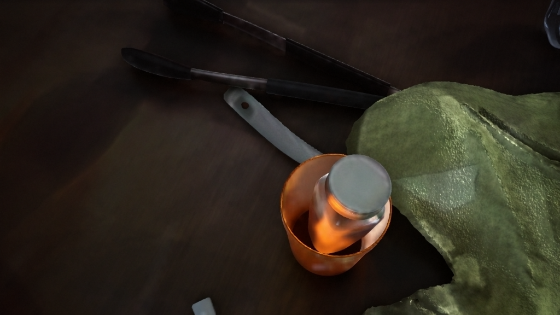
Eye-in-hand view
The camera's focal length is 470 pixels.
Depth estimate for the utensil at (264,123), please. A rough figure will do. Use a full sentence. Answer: The distance between the lens and the utensil at (264,123) is 45 cm.
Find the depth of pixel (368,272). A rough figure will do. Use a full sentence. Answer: Pixel (368,272) sits 39 cm from the camera.
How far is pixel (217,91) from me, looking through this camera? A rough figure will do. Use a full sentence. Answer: The z-distance from the camera to pixel (217,91) is 47 cm.
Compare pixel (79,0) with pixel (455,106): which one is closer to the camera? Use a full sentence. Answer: Out of pixel (79,0) and pixel (455,106), closest to the camera is pixel (455,106).
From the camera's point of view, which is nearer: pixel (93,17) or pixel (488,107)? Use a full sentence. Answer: Between pixel (93,17) and pixel (488,107), the one closer to the camera is pixel (488,107).
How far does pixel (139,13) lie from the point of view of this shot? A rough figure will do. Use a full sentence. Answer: Pixel (139,13) sits 52 cm from the camera.
